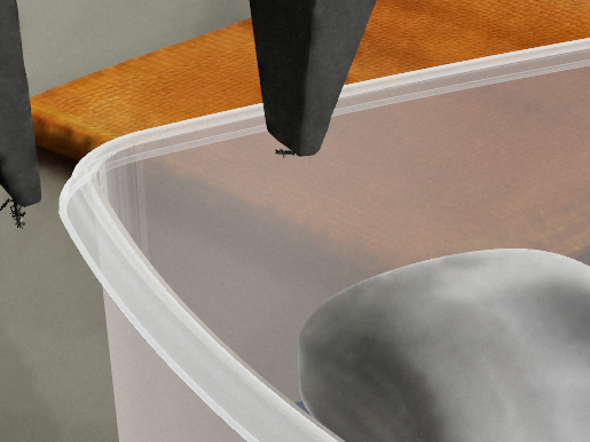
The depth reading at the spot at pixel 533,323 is 50.4 centimeters.
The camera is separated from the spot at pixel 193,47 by 76.2 centimeters.
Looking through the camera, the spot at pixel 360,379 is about 51.2 centimeters away.
